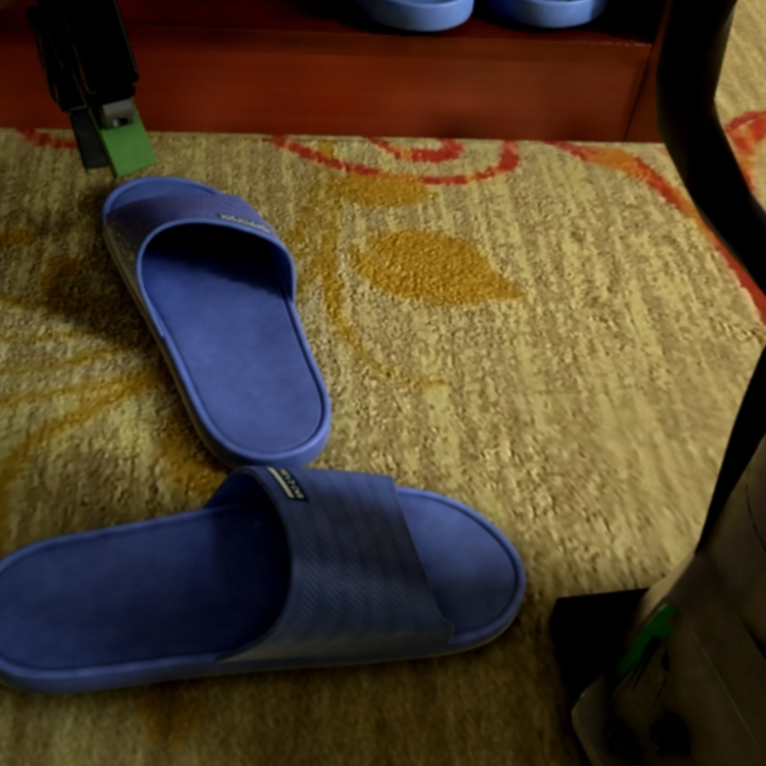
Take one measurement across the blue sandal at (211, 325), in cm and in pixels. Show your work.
Physical size ≈ 9.1 cm
Endpoints: (161, 350), (295, 285)
Size in the image = √((295 − 161)² + (350 − 285)²) = 149 px
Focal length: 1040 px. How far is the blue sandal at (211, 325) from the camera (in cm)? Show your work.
Distance = focal length × physical size / size in the image = 1040 × 9.1 / 149 = 63.5 cm
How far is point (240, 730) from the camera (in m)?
0.47
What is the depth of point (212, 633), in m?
0.48
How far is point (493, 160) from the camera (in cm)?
80.3
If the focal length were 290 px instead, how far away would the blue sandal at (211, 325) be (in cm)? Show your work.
Distance = focal length × physical size / size in the image = 290 × 9.1 / 149 = 17.7 cm
